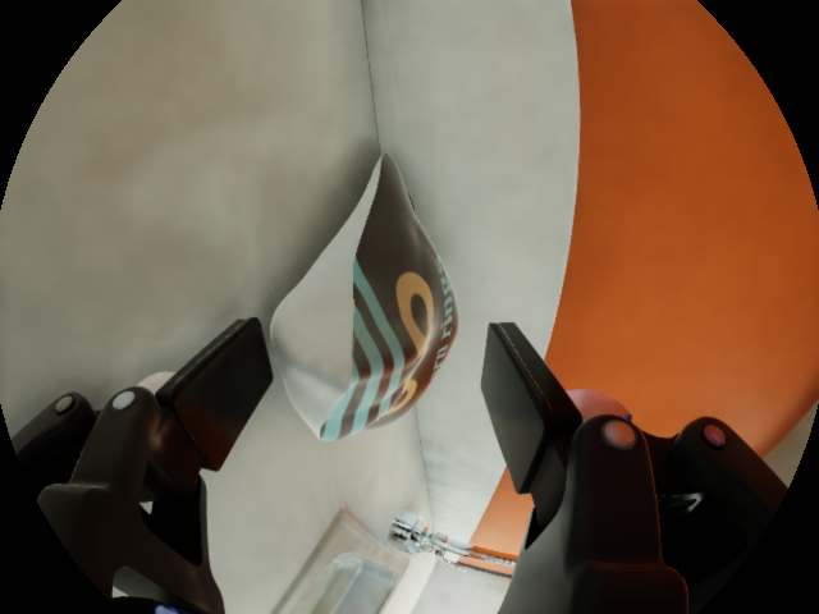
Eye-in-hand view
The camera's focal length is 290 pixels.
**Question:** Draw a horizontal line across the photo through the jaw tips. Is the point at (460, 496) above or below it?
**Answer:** Below

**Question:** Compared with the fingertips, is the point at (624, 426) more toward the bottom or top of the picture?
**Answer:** Bottom

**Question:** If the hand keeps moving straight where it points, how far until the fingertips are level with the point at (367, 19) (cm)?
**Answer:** 7.9 cm

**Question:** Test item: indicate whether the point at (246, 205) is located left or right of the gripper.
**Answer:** Left

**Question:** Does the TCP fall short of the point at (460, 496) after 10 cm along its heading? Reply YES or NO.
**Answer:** YES

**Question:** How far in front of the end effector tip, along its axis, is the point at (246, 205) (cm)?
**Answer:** 1.7 cm

